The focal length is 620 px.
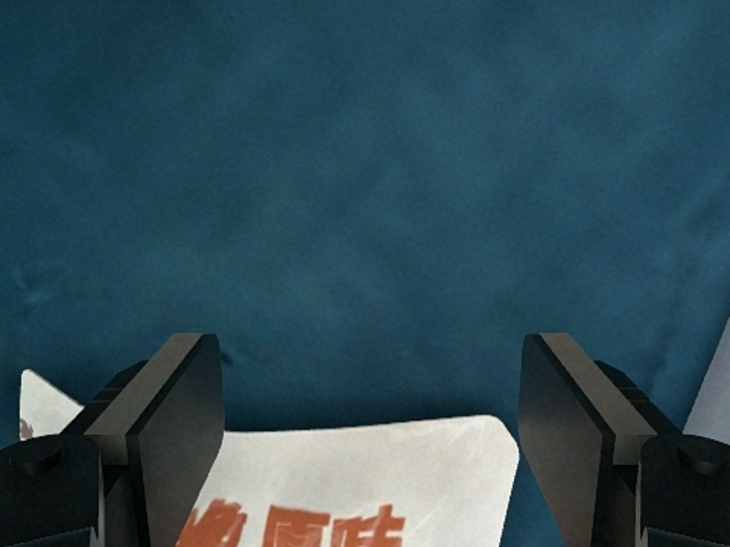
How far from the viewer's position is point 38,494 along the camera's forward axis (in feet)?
0.200

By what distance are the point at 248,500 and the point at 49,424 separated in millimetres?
49

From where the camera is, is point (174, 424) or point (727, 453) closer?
point (727, 453)

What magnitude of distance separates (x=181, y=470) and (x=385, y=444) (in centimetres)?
6.6

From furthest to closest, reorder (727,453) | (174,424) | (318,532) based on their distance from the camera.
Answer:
(318,532) > (174,424) > (727,453)

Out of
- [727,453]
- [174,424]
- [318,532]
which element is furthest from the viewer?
[318,532]

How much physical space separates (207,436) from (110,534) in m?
0.034

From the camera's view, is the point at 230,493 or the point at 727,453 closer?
the point at 727,453

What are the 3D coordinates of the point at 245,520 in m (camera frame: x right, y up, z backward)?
(-0.028, -0.058, -0.145)

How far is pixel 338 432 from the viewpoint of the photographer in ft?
0.483

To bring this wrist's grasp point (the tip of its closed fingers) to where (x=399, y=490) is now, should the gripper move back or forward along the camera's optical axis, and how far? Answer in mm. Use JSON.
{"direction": "forward", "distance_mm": 34}

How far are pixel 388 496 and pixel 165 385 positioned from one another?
74 millimetres

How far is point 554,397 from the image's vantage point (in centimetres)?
9.2

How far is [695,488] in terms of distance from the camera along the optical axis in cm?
6.1

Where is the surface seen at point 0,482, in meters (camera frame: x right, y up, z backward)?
(-0.037, -0.021, -0.063)

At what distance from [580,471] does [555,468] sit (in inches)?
0.42

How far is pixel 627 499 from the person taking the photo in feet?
0.230

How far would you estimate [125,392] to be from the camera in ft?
0.277

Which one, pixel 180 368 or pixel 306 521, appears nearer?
pixel 180 368

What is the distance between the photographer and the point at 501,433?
0.148 metres

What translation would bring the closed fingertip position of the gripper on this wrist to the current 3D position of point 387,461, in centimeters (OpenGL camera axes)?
(0.4, -2.3, -3.6)

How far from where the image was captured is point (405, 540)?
0.141 m

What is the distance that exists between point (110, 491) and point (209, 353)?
3.6 cm

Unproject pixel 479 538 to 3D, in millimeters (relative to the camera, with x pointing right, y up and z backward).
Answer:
(29, -66, -154)

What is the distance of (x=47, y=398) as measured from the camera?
0.142 metres

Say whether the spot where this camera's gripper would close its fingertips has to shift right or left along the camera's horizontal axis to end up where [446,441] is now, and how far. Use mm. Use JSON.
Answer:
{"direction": "right", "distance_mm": 18}

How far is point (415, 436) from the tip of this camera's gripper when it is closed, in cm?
4.4
